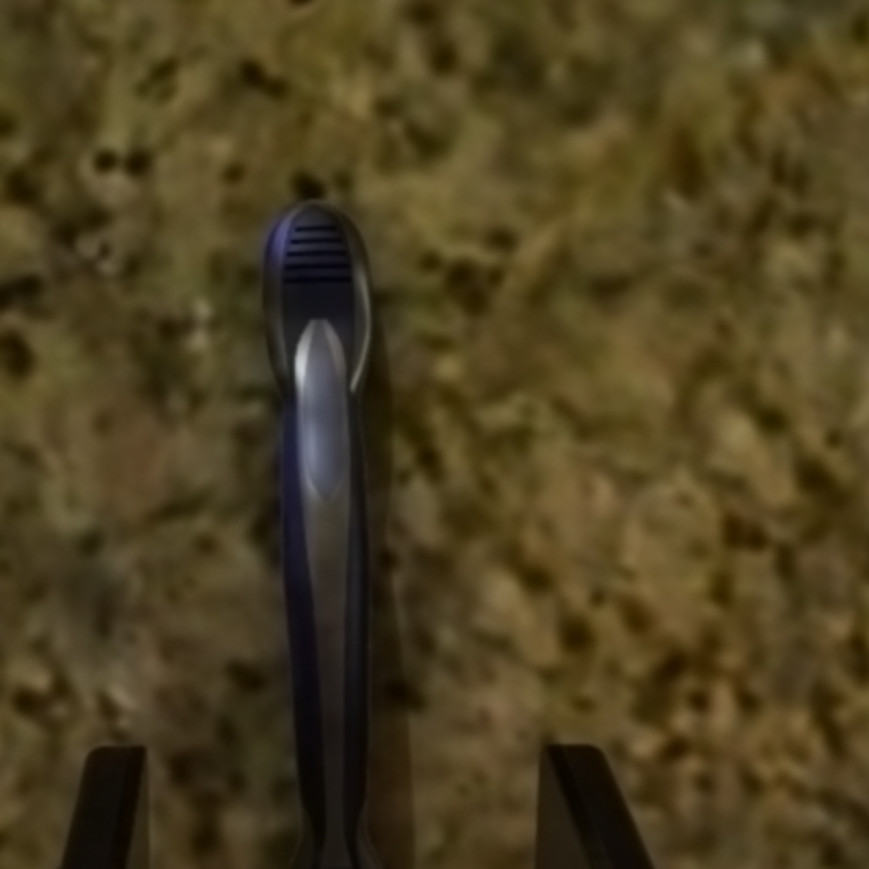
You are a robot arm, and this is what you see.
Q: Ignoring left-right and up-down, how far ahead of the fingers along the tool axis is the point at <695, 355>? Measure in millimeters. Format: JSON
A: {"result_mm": 94}
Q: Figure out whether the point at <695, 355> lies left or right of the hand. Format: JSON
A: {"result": "right"}
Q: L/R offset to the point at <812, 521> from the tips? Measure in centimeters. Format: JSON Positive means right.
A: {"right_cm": 7.8}
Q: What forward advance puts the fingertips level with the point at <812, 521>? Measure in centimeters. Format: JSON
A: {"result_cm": 8.3}
